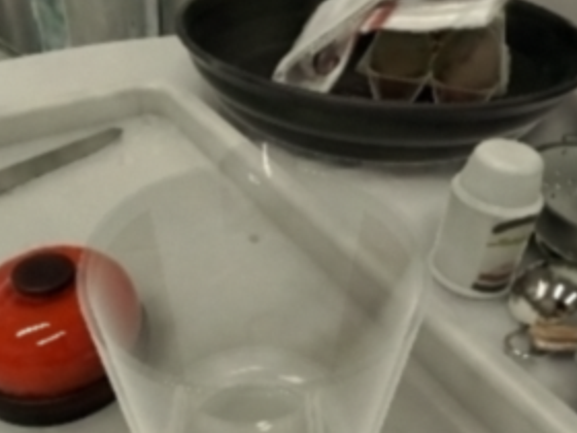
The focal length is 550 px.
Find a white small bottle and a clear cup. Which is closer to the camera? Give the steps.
White small bottle: at (477, 229), depth ≈ 24.4 cm
Clear cup: at (233, 343), depth ≈ 19.9 cm
Compare the depths: 19.9 < 24.4
Closer to the camera: clear cup
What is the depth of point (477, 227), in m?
0.24
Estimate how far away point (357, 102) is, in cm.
30.4
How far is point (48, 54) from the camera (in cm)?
50.7
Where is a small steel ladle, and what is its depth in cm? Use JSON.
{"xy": [549, 300], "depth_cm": 23.8}
